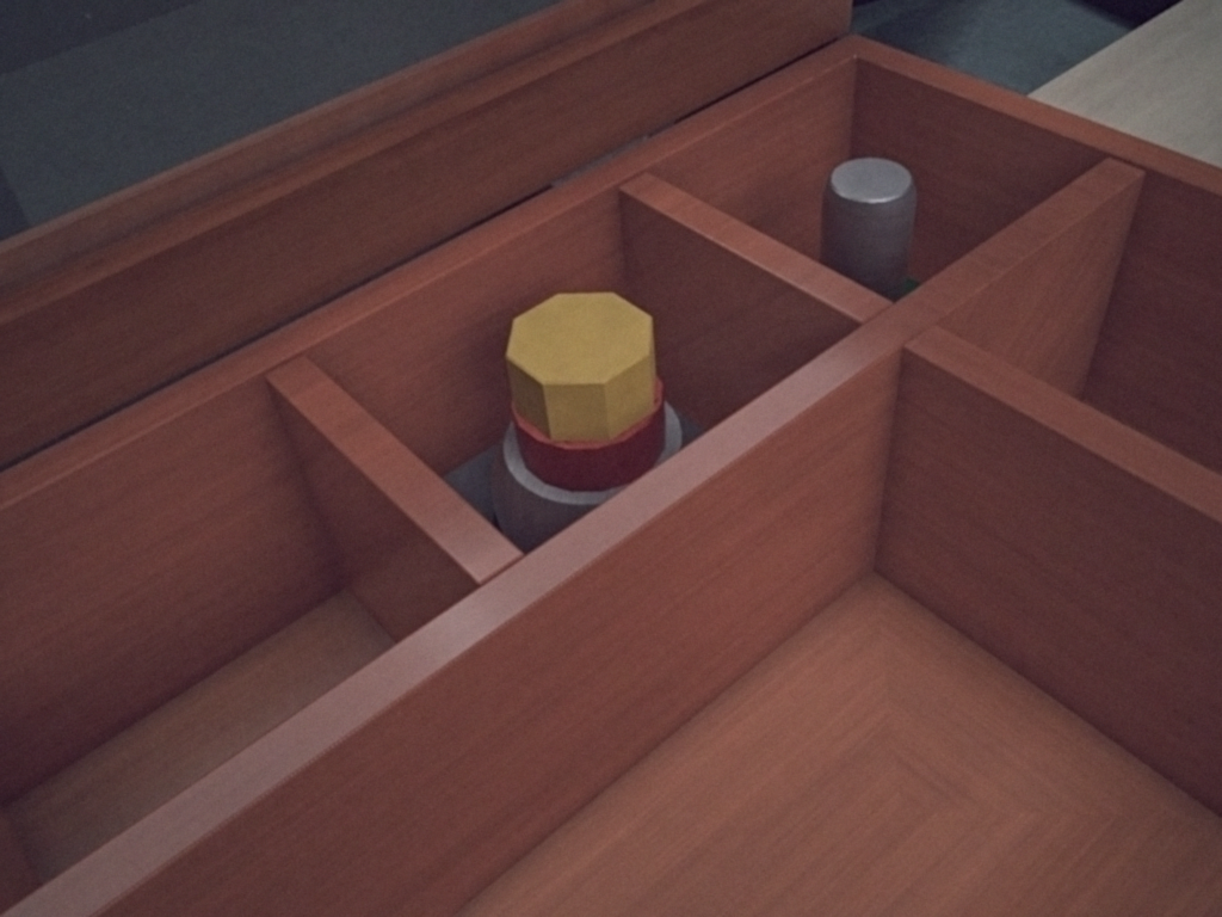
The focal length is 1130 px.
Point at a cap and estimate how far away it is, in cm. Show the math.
Location: (602, 386)
Endpoints: (507, 366), (655, 366)
Size in pixels = 655 - 507 = 148 px
Real size: about 2.1 cm
Depth = focal length * real size / size in pixels = 1130 * 2.1 / 148 = 16.0 cm
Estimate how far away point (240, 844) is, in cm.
11.3
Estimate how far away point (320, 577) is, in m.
0.187
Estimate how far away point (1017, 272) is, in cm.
16.5
